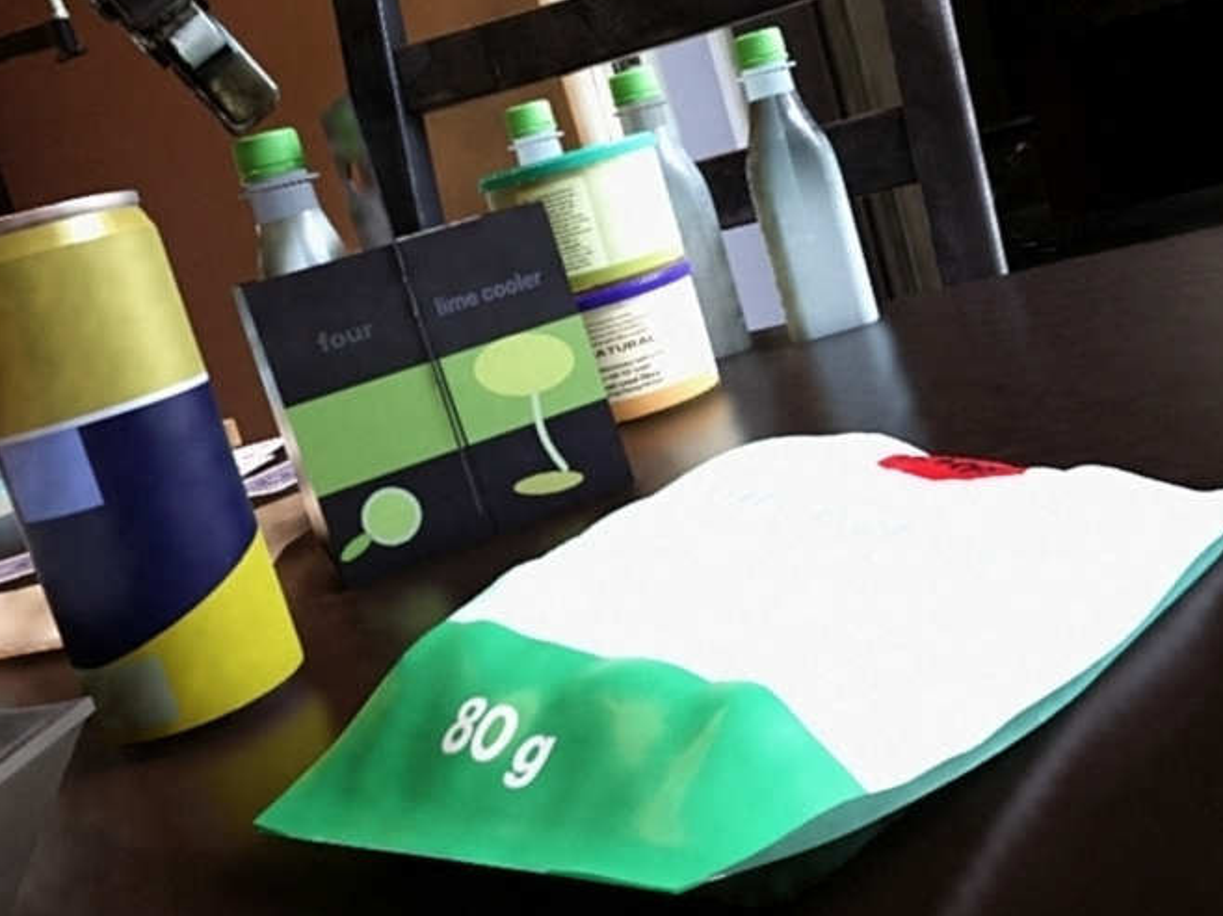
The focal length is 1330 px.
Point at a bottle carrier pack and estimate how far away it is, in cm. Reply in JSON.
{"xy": [441, 424], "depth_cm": 47.5}
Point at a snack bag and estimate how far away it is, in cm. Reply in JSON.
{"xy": [686, 617], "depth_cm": 26.4}
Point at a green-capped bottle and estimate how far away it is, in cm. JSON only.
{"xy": [279, 173], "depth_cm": 51.6}
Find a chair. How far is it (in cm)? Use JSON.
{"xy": [573, 30], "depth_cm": 88.0}
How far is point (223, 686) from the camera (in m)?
0.355
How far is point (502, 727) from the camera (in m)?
0.238
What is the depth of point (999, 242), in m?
0.791
